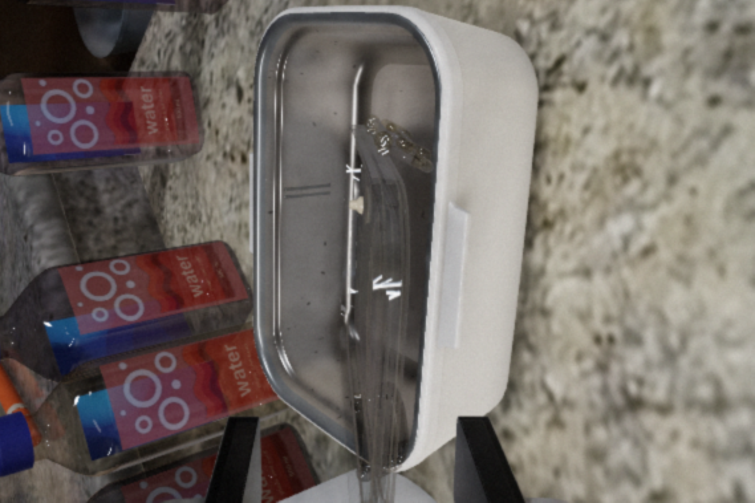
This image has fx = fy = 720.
For alignment with point (665, 289), is a left correction of the hand required?
no
would 37 millimetres of forward travel leave the gripper short of point (665, 289)
yes
How far off is point (599, 19) from the hand's fingertips in mm?
I'd put it at 179 millimetres.
For pointing straight at point (665, 289), is the needed shift up or down in the camera frame?
Up.
By how much should the gripper move forward to bring its tips level with point (514, 431) in mm?
About 132 millimetres, forward only.
Should the end effector go left or right so it's aligned with point (514, 431)?
From what I can see, right.
